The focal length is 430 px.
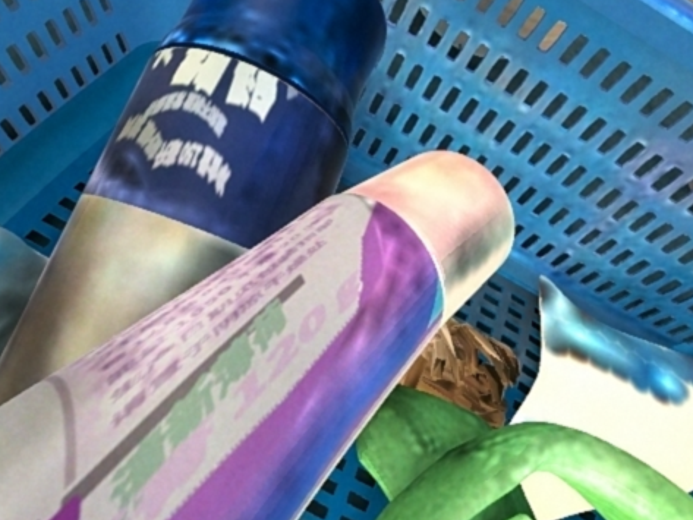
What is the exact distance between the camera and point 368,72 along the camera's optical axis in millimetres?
105

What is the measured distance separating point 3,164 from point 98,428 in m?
0.14

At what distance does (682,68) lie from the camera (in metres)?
0.12

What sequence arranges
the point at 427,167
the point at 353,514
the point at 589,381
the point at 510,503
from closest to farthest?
1. the point at 427,167
2. the point at 510,503
3. the point at 353,514
4. the point at 589,381

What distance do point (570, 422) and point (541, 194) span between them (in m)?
0.09

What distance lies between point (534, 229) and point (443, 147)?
0.06 meters

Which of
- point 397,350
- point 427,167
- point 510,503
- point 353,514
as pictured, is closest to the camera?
point 397,350

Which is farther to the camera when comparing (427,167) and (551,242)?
(551,242)

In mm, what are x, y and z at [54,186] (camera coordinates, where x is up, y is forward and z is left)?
(25, 147, 100)

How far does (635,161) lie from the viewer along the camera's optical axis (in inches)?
5.72

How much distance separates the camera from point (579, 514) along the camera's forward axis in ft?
0.53

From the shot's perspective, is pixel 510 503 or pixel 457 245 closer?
pixel 457 245

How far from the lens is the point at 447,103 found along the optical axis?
226 mm

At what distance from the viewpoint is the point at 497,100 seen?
14.7cm

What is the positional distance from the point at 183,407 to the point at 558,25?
0.749 ft

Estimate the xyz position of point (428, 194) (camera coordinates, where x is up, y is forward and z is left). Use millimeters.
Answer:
(12, 75, -14)

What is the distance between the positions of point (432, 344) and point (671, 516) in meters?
0.06

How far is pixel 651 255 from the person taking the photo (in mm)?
166

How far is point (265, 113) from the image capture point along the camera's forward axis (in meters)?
0.08

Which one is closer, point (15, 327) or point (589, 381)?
point (15, 327)

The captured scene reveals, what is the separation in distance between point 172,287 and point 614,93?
14.1 centimetres

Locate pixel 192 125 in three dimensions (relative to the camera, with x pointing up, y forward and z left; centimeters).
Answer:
(2.4, 7.7, 2.8)

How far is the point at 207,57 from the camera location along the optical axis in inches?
3.12
